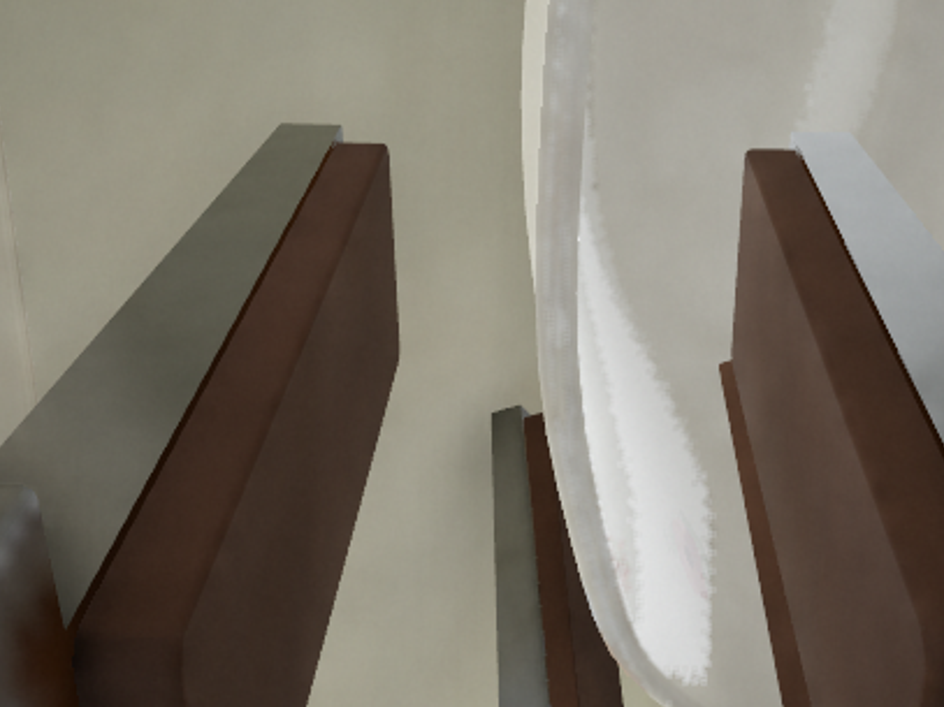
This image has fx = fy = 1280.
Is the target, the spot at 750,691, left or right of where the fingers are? right
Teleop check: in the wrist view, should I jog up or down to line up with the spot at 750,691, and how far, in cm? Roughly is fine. down: 8
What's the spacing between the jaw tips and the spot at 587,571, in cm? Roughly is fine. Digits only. 4
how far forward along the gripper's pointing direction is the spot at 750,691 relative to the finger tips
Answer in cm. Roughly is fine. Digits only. 4
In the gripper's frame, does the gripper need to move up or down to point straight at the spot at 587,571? down
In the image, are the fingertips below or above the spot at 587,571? above
